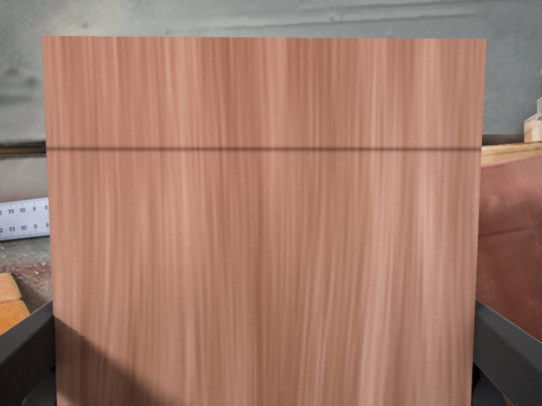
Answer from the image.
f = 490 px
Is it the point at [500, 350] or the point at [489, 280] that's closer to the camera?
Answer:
the point at [500, 350]
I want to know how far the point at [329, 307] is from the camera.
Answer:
9.4cm
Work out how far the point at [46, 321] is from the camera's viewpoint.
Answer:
9.0cm
